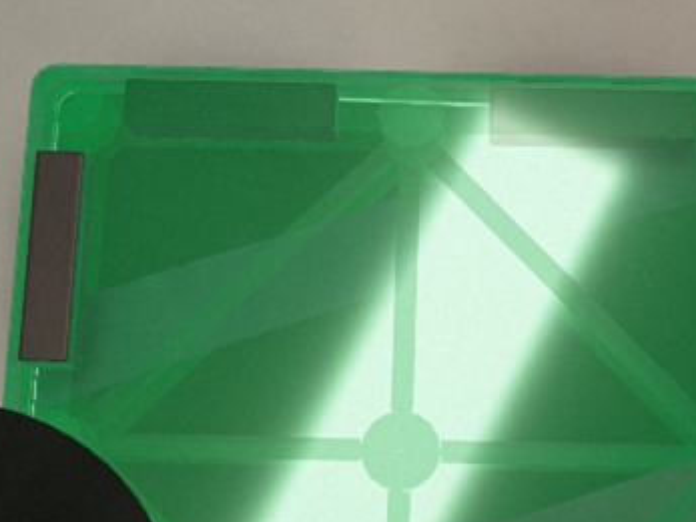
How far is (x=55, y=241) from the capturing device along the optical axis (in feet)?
0.43

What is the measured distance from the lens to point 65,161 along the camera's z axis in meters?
0.13

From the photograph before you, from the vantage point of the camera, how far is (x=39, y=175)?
0.436 ft

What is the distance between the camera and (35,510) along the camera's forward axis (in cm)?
3.6

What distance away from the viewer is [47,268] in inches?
5.14

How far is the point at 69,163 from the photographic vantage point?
0.13 m

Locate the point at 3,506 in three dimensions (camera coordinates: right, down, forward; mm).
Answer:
(-9, 6, 35)

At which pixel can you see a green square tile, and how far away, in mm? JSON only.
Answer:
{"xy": [362, 400], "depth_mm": 125}

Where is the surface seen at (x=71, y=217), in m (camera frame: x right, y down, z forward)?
(-0.026, -0.004, 0.132)

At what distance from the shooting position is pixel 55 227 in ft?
0.43

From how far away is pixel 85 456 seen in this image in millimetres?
39
